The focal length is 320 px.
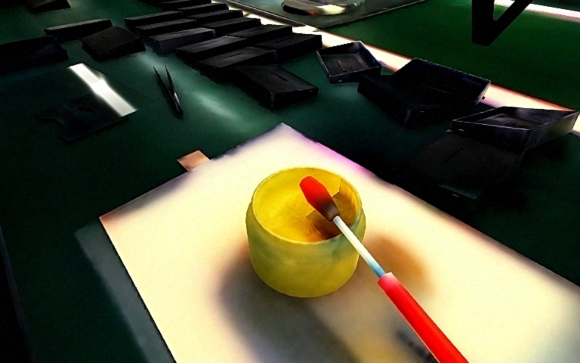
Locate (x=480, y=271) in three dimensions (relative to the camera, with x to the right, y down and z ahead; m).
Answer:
(0.101, 0.047, 0.169)

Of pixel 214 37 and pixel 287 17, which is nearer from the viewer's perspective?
pixel 214 37

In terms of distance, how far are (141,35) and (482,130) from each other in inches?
17.48

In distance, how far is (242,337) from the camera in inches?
5.62

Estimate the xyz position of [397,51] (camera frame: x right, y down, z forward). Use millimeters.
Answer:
(142, -171, 423)

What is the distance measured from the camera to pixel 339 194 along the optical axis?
0.555 feet

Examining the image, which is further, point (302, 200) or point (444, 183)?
point (444, 183)

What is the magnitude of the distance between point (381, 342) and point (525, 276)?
0.291ft

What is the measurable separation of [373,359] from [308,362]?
0.03 m

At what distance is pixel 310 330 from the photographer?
145 mm

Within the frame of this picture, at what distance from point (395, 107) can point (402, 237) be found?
14.2cm

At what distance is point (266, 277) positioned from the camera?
6.11 inches

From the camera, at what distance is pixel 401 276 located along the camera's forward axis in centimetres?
16.6

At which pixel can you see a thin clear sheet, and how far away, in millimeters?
[66, 110], 289 millimeters

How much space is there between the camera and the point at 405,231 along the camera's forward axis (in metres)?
0.19

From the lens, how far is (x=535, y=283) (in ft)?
0.54

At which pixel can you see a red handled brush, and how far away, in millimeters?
(446, 352), 104 millimeters

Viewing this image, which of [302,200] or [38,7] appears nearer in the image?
[302,200]

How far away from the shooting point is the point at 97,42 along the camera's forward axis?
0.41m
